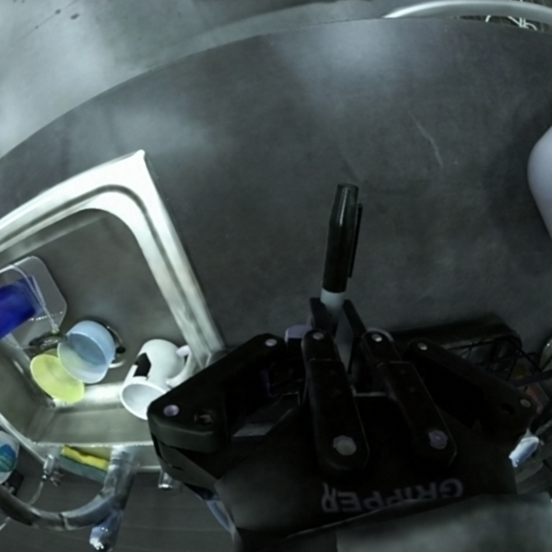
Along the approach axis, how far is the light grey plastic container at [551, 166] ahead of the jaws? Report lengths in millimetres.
66 millimetres
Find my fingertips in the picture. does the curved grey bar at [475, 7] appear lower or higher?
higher
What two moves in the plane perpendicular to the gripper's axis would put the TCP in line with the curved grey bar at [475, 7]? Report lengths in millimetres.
right: 195 millimetres and up: 289 millimetres
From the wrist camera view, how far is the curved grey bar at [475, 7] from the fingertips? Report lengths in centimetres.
39.1 centimetres
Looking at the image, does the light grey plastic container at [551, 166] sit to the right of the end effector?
yes
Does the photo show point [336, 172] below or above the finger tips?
above
